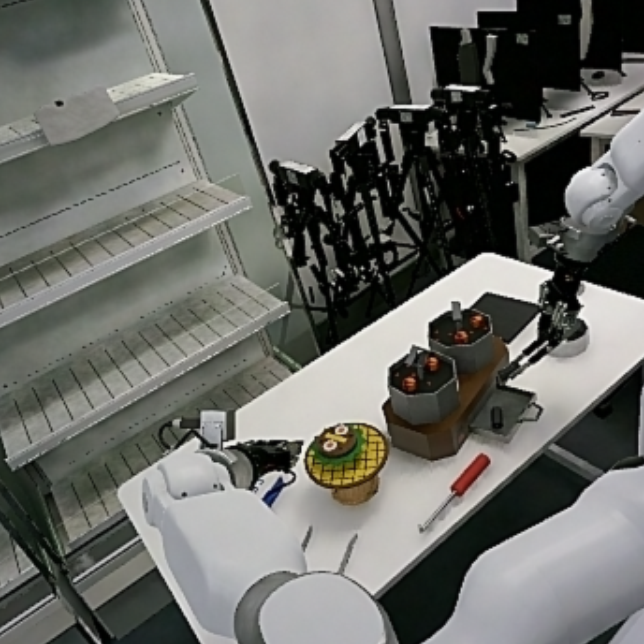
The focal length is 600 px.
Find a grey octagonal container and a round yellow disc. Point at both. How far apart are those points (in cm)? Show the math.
Grey octagonal container: at (439, 382), depth: about 115.3 cm
Round yellow disc: at (356, 470), depth: about 107.4 cm
Gap across the image: about 21.9 cm
Depth gap = 115.3 - 107.4 = 7.9 cm
Total distance = sqrt(gap across the image^2 + depth gap^2) = sqrt(21.9^2 + 7.9^2) = 23.3 cm
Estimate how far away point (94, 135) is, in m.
1.796
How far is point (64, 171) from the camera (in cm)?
177.9
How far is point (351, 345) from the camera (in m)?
1.557
